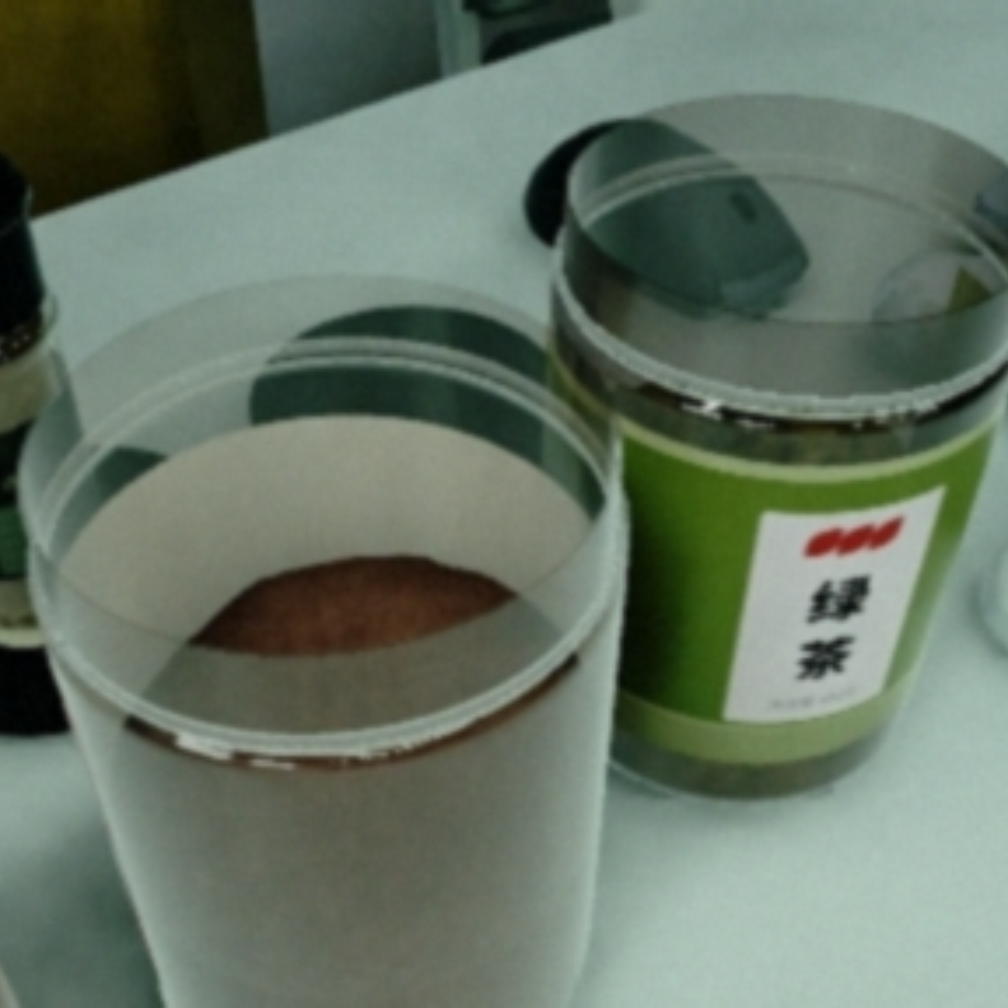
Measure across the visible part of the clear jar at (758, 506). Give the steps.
Actual span ~ 13.9 cm
Opposite edges: (712, 801), (823, 98)
Apparent span = sqrt((823 - 712)**2 + (801 - 98)**2) = 712 px
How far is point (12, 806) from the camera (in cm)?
27.0
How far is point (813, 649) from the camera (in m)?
0.233
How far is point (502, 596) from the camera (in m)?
0.233
